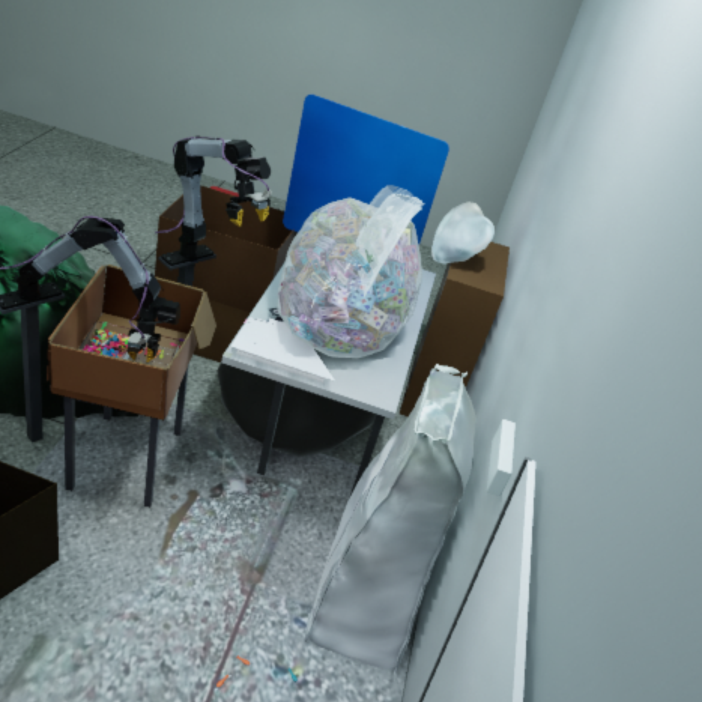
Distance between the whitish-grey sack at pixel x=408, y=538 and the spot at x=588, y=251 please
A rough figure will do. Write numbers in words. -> One hundred five centimetres
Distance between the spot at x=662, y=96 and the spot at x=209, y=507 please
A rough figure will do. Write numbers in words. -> Two hundred five centimetres
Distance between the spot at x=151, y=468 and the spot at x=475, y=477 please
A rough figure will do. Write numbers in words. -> One hundred twelve centimetres
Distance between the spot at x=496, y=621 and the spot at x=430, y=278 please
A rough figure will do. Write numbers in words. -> One hundred ninety-five centimetres
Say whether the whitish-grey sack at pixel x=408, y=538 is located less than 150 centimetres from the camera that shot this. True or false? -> False
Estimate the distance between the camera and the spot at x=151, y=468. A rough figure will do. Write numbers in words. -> Two hundred fifty-eight centimetres
